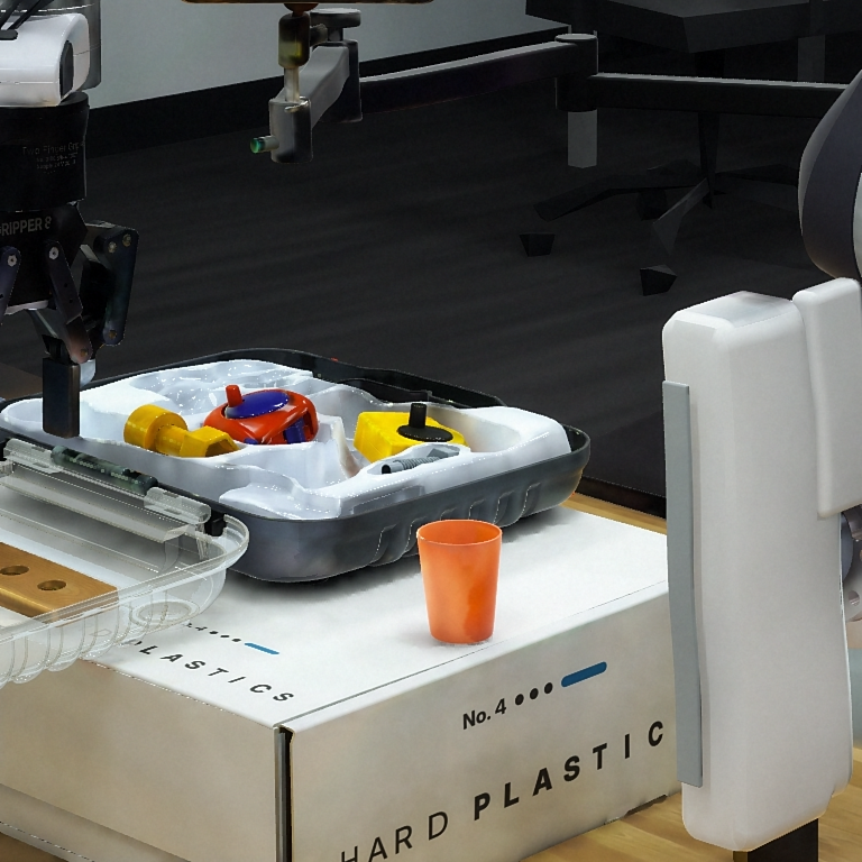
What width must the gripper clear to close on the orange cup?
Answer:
Roughly 0.04 meters.
